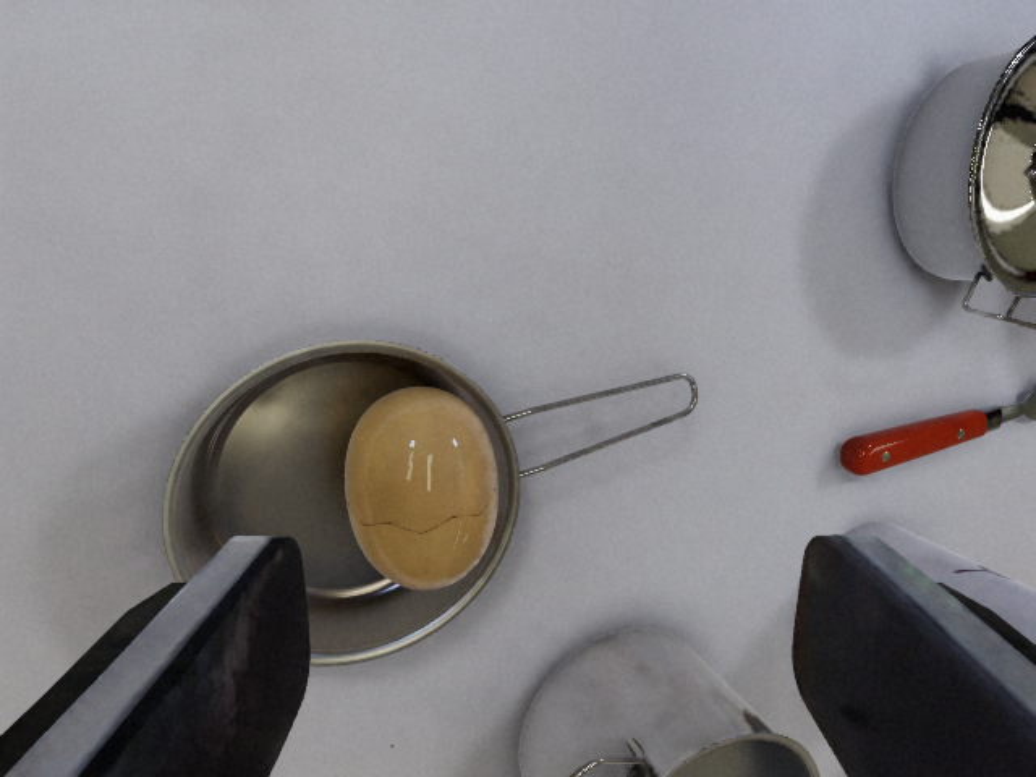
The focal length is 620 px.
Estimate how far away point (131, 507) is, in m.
0.179
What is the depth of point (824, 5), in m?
0.228
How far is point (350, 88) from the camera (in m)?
0.176
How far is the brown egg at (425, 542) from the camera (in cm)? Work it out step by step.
Physical span ≈ 3.7 cm
Opposite edges: (361, 548), (492, 536)
Span in pixels = √((492 - 361)² + (548 - 536)²) = 132 px
Depth = focal length · physical span / span in pixels = 620 · 3.7 / 132 = 17.4 cm
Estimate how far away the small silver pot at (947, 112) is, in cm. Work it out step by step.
Physical span ≈ 9.7 cm
Opposite edges: (964, 63), (964, 312)
Span in pixels = 312 - 63 = 249 px
Depth = focal length · physical span / span in pixels = 620 · 9.7 / 249 = 24.2 cm
